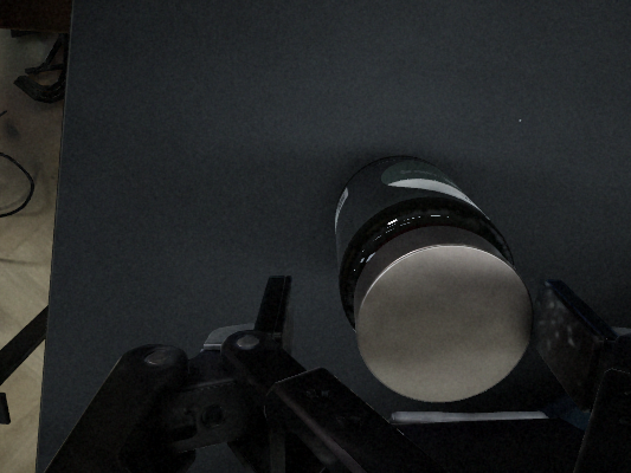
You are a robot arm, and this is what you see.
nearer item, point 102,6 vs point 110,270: Point 102,6
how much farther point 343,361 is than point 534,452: 21 centimetres
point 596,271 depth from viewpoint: 28 centimetres
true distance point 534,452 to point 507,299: 7 centimetres
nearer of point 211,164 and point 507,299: Point 507,299
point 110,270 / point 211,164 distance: 8 centimetres
